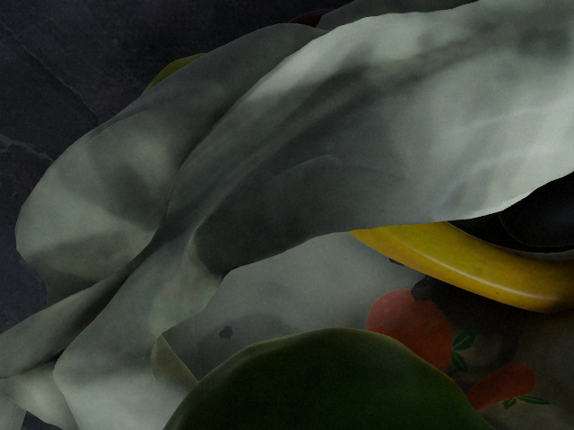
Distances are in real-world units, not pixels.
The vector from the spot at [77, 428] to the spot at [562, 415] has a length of 169 millimetres.
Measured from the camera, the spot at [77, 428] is 153 millimetres away.
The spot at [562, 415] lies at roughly 163 millimetres from the camera.
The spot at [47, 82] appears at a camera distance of 243 millimetres.
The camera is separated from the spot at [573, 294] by 191 millimetres.
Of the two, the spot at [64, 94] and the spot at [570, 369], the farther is the spot at [64, 94].
